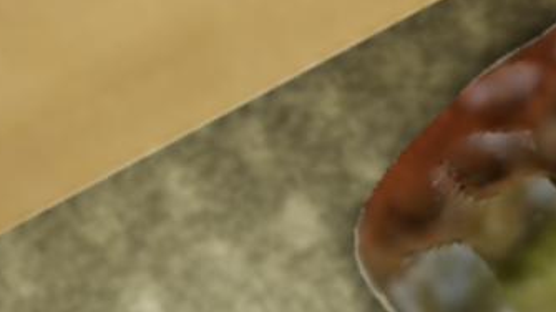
how far between the point at (264,166) and the point at (319,131)
Report lengths in cm. 1.9 centimeters.
Guess how far the point at (319,131) is from the lens. Report lengths in cm. 55.0 centimeters.
What is the distance between the camera and the point at (264,166), in cm? 54.7 centimeters.
Estimate the real-world distance between the point at (329,82) and the point at (351,229). Report lengths in cm. 4.8 centimeters.
The point at (88,10) or the point at (415,37): which one is farther away from the camera? The point at (415,37).
Tell me how far it is between the point at (415,37) and the point at (88,10). Report lengths in cm. 20.6 centimeters.
How far is the point at (351,229) from where the picture was taken, in cm? 53.7 centimeters.
How far does the point at (329,82) lie from the point of view of this shot, in cm? 55.6 centimeters.
